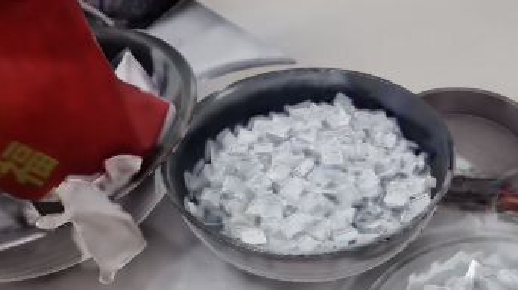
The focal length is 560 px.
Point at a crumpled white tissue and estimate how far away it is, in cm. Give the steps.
Pixel: (90, 205)
Endpoints: (56, 196), (128, 260)
Size in pixels = sqrt((128 - 56)^2 + (260 - 196)^2) = 96 px
Actual size: about 7.5 cm
Distance from the camera = focal length * actual size / size in pixels = 560 * 7.5 / 96 = 43.8 cm
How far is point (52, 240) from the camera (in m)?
0.471
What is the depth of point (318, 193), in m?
0.513
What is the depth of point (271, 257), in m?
0.440
